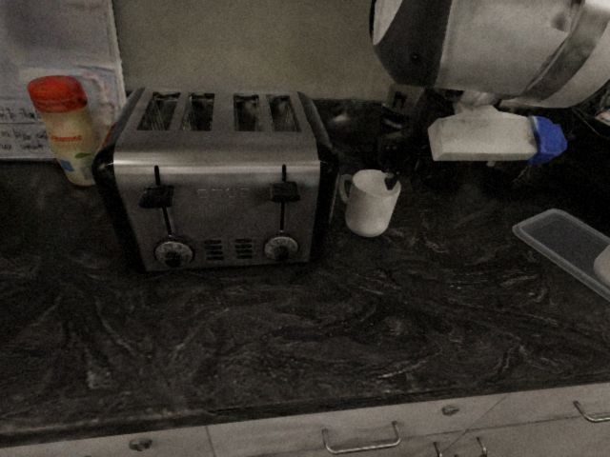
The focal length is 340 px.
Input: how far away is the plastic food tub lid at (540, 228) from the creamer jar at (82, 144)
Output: Around 82 cm, point to point.
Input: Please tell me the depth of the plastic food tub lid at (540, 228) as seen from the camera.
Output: Estimated at 63 cm.
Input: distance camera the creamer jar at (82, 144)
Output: It's 55 cm away.
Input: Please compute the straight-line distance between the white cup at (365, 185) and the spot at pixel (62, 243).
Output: Estimated: 48 cm.
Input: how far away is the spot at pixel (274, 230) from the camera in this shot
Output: Close to 44 cm.
